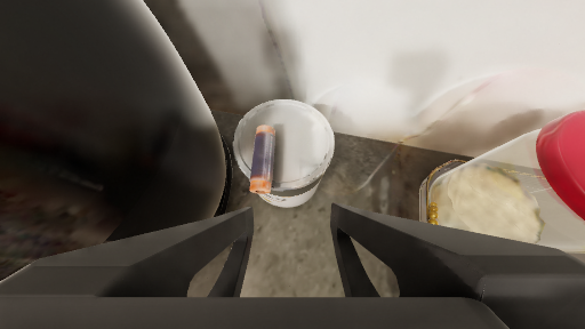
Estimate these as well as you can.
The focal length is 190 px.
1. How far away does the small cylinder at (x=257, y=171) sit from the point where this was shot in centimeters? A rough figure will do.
~15 centimeters
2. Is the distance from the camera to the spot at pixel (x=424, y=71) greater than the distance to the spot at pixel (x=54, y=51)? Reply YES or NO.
YES
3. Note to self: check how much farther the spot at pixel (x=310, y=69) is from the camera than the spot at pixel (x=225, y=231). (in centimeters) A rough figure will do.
~16 centimeters
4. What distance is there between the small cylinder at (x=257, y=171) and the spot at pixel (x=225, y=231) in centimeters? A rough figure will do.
~9 centimeters
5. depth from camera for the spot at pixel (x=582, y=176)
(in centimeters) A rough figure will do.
~12 centimeters
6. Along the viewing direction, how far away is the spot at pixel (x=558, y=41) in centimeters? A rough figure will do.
~15 centimeters
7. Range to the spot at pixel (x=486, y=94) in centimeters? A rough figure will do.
~20 centimeters
